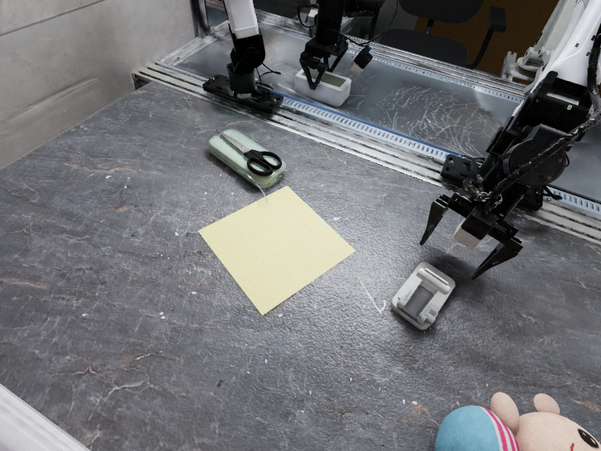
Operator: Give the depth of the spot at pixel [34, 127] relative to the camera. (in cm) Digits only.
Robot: 74.7
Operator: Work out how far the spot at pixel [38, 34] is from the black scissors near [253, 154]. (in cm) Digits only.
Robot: 50.0
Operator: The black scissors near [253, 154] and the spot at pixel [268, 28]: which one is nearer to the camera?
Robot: black scissors near [253, 154]
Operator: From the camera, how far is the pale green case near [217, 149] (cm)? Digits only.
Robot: 69.5
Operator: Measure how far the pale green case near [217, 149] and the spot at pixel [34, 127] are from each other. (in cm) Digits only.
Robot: 42.0
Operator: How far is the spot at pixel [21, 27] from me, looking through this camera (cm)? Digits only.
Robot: 65.6
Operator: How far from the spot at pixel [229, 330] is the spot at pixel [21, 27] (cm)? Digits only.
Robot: 71.1
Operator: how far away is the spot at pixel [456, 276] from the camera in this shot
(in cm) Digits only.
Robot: 56.6
